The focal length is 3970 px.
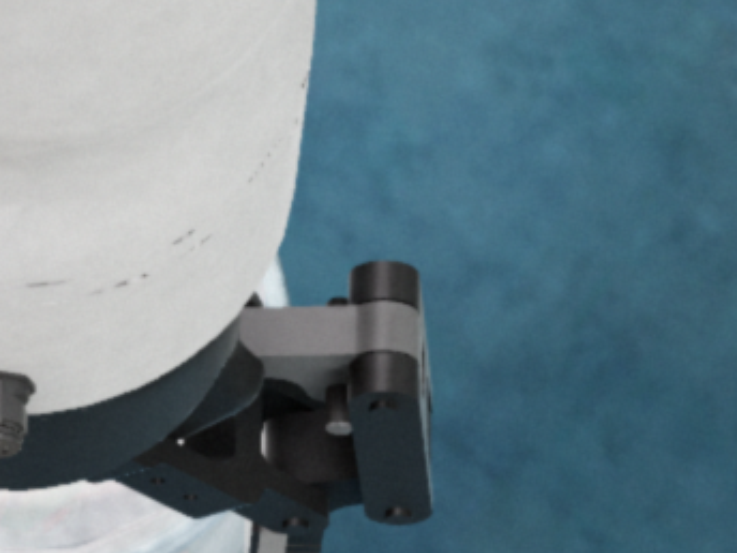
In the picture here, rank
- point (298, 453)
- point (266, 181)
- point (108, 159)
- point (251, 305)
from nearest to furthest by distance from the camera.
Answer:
point (108, 159) → point (266, 181) → point (251, 305) → point (298, 453)

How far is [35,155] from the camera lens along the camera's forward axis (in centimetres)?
51.6

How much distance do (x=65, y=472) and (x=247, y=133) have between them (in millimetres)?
99

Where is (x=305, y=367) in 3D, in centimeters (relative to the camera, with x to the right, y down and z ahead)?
(-1.1, 1.5, 66.7)

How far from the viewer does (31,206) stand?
53.2 centimetres

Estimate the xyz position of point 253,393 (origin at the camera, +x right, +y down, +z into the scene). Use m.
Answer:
(-0.019, 0.020, 0.665)

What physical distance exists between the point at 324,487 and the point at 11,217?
185 millimetres

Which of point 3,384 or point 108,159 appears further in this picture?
point 3,384

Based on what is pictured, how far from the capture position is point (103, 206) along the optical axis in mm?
536

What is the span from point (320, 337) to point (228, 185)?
116 millimetres

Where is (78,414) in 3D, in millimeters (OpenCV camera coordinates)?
(-44, 21, 607)

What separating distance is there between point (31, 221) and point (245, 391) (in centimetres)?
13.3

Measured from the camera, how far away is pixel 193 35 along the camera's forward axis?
498mm

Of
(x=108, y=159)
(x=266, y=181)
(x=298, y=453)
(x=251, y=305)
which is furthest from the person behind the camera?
(x=298, y=453)

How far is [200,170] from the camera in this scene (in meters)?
0.542

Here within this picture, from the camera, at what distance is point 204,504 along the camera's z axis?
689 millimetres

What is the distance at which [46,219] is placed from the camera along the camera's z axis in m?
0.535

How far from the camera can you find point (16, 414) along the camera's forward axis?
0.571m

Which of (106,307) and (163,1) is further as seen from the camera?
(106,307)

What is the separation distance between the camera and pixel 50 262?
1.778 ft

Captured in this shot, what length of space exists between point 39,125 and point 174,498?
0.192 meters

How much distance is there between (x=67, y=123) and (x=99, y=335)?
68 millimetres

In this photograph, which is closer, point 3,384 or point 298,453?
point 3,384
